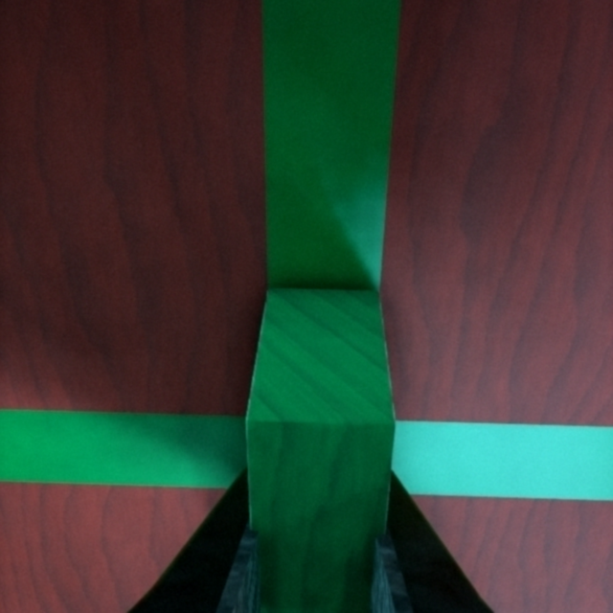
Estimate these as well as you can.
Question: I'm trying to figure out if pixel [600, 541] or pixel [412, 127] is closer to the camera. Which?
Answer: Pixel [412, 127].

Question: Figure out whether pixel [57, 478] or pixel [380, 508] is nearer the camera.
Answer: Pixel [380, 508].

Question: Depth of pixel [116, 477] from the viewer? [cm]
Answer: 10.3 centimeters.

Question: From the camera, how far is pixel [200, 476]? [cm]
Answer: 10.3 centimeters.

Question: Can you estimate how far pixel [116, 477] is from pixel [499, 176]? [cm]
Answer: 7.0 centimeters.

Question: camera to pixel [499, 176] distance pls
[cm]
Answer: 7.8 centimeters.

